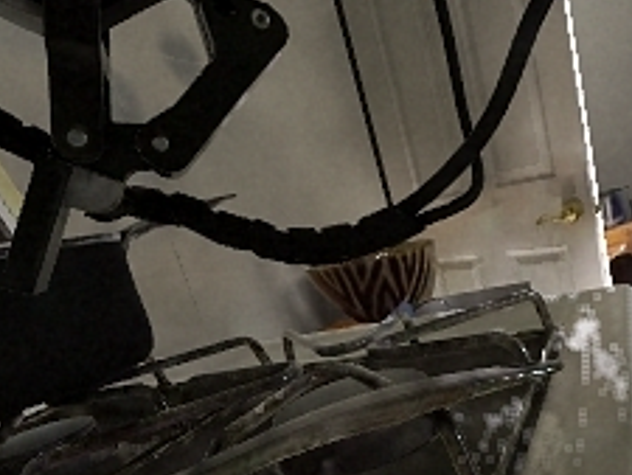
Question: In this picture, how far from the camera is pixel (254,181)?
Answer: The range from the camera to pixel (254,181) is 1.429 m.

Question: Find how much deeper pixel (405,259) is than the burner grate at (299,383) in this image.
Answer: With the burner grate at (299,383) set to zero depth, pixel (405,259) sits at 0.989 m.

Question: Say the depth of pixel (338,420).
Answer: Seen from the camera, pixel (338,420) lies at a depth of 0.180 m.

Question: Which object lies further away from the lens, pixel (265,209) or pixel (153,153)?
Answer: In this photo, of pixel (265,209) and pixel (153,153), the more distant one is pixel (265,209).

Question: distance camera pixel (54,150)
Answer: In camera coordinates, pixel (54,150) has a depth of 0.197 m.

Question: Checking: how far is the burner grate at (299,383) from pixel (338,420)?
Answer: Straight-line distance, the burner grate at (299,383) to pixel (338,420): 0.113 m.

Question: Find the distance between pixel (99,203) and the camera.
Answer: Seen from the camera, pixel (99,203) lies at a depth of 0.198 m.

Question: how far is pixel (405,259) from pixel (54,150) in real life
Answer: The distance from pixel (54,150) to pixel (405,259) is 1.119 m.

